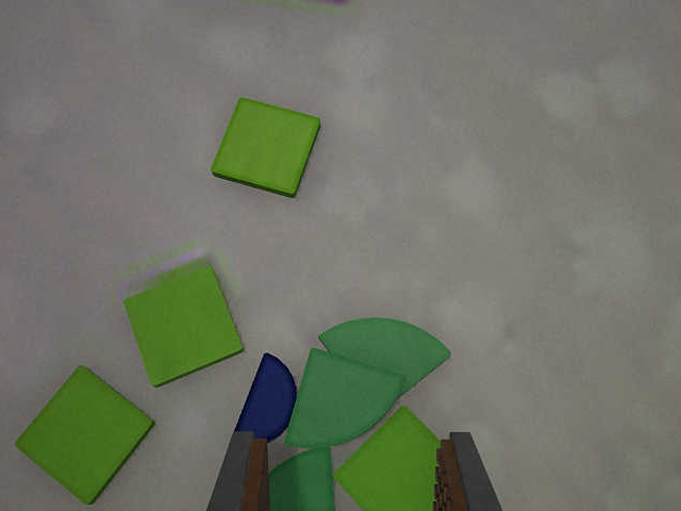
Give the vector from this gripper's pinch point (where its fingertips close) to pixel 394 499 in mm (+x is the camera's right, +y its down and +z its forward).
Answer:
(11, 12, 20)

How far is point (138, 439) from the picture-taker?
0.189 metres

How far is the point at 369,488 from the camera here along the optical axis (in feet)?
0.604

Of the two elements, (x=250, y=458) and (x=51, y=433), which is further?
(x=51, y=433)

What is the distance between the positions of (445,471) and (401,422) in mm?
37

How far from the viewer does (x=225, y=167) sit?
0.214 metres

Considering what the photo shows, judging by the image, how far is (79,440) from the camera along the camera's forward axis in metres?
0.189

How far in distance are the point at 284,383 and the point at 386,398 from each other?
1.07 inches

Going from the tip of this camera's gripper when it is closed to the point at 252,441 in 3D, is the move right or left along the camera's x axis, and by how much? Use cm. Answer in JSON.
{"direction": "left", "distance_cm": 2.1}

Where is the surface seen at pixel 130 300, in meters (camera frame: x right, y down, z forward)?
(-0.058, 0.012, 0.201)

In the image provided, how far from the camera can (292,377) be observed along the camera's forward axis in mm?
194

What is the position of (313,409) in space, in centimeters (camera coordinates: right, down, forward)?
(-0.7, 4.0, 18.9)

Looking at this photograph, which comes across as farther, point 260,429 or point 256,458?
point 260,429

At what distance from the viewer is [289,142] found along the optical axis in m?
0.216

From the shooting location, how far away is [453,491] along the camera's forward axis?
0.472ft

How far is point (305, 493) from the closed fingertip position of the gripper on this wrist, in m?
0.026

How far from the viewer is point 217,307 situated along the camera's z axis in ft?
0.657

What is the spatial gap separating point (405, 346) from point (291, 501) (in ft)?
0.161

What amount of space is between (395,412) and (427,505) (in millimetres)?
24

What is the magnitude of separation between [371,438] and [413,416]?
0.012 m

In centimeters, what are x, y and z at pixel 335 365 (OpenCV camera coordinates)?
(-0.1, 2.9, 19.1)

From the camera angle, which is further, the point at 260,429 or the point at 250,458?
the point at 260,429

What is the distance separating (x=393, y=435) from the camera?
18.8 cm

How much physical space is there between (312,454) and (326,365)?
2.2 centimetres

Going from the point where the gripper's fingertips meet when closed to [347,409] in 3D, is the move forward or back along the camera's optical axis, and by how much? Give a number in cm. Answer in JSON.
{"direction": "forward", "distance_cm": 2.5}
